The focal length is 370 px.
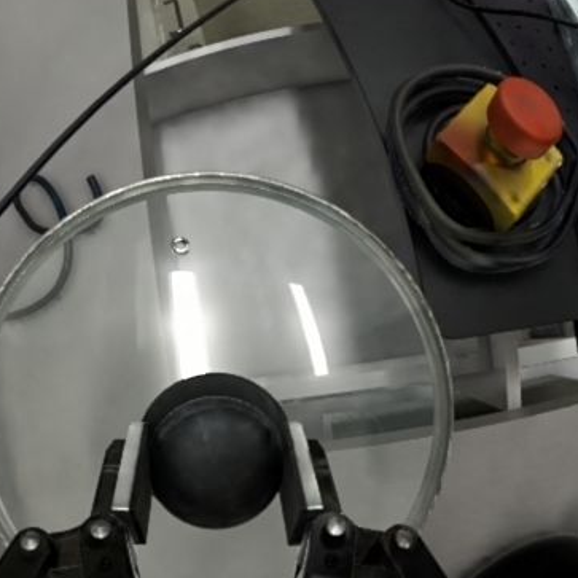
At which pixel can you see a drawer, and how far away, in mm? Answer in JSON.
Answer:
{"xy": [166, 27], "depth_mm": 673}

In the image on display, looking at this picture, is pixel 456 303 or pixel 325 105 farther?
pixel 325 105

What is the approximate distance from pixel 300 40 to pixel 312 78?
9.2cm

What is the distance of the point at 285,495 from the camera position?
0.103 meters

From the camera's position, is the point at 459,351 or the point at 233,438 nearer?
the point at 233,438

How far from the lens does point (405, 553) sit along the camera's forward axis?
74mm

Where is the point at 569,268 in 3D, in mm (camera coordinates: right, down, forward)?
(236, -30, 254)

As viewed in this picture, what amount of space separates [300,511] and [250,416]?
0.110ft

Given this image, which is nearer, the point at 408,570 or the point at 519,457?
the point at 408,570

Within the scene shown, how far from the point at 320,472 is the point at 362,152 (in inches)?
19.57

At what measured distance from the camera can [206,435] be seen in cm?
10.1

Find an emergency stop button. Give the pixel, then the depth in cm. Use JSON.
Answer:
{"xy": [507, 153], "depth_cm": 20.0}

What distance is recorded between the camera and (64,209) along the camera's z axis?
1.082 feet

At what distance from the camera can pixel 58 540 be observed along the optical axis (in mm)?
64

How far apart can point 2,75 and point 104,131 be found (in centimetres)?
28.0

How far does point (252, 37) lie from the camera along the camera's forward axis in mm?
425

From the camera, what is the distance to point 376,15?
29.5 centimetres

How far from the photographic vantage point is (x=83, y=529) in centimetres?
6.5

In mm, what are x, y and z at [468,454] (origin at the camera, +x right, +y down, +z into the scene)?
(164, 131, 276)
